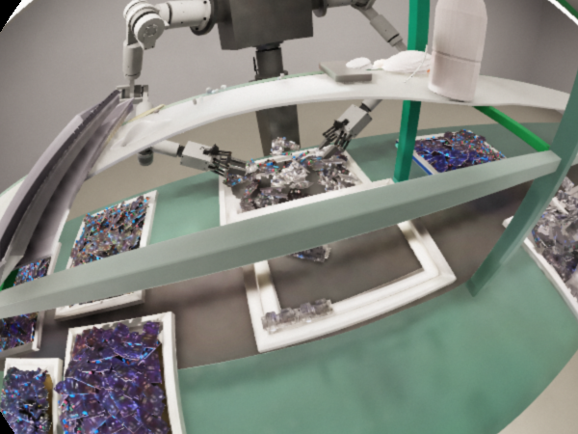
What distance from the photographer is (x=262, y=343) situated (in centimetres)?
47.4

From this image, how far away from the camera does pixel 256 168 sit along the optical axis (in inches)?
33.39

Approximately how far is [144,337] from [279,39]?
0.991 metres

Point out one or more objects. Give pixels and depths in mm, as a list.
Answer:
- flat grey box (330, 69): 416 mm
- pale bottle (451, 76): 298 mm

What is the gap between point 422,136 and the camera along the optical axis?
96.8 centimetres

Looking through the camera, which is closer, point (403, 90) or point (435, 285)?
point (403, 90)

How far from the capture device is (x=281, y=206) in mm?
716

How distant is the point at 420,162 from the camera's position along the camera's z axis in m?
0.834

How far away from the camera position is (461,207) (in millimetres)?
683

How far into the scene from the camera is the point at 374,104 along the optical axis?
0.780 meters

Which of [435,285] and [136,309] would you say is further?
[136,309]

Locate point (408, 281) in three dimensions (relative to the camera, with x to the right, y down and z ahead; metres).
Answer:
(0.279, 0.151, 0.539)

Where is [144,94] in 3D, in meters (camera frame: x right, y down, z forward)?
(-0.568, -0.461, 0.800)

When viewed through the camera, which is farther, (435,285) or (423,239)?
(423,239)

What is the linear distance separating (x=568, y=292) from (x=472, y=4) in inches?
29.54

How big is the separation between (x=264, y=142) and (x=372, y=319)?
2.910ft

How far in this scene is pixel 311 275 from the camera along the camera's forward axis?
23.56 inches

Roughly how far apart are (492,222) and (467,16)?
2.102ft
